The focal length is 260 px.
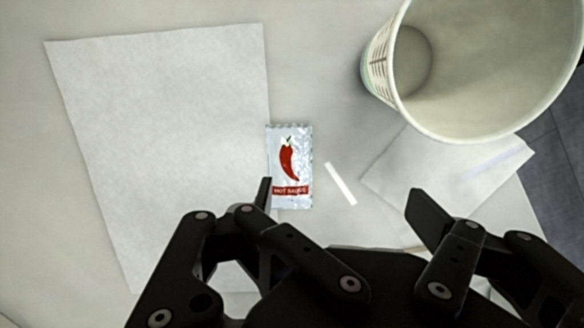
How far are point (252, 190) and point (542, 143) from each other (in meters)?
1.50

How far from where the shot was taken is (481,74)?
169 millimetres

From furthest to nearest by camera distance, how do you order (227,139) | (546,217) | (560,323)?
(546,217) > (227,139) > (560,323)

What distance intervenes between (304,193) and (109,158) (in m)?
0.20

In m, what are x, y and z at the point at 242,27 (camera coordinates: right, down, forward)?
(-0.041, -0.115, 0.215)

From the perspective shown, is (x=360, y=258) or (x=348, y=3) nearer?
(x=360, y=258)

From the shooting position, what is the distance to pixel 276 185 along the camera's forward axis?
0.843ft

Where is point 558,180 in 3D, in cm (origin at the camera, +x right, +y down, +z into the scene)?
(127.4, 8.1, 122.8)

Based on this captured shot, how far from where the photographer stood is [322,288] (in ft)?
0.24

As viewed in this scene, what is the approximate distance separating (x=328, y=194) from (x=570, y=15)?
0.20 metres

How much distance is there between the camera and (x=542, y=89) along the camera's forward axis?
0.13 meters

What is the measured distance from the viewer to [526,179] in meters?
1.23

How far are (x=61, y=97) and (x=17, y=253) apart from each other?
0.651 ft

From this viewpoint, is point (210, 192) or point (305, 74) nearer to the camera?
point (305, 74)

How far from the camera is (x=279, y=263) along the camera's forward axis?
3.86 inches

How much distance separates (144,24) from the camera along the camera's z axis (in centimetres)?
21.7

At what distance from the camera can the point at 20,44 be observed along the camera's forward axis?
222 millimetres
